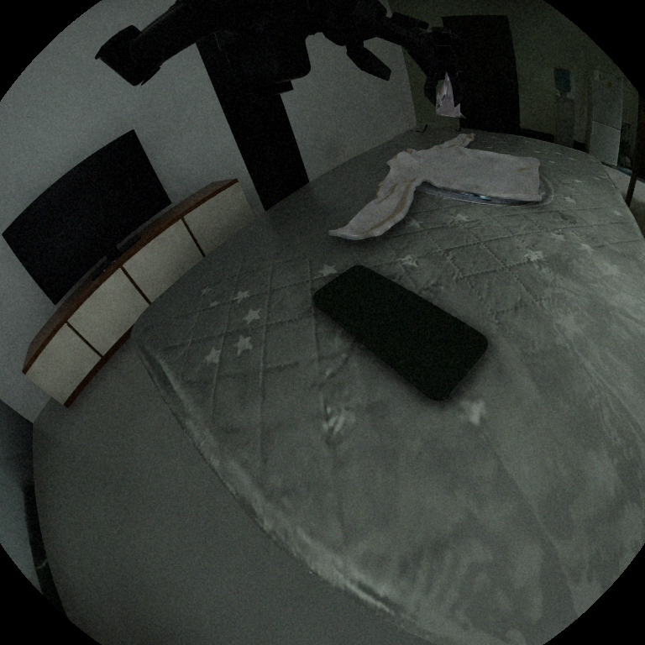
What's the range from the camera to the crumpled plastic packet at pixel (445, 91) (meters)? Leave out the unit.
0.360
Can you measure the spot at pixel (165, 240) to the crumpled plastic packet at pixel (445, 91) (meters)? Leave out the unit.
1.660
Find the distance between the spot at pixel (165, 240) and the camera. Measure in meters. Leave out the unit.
1.459
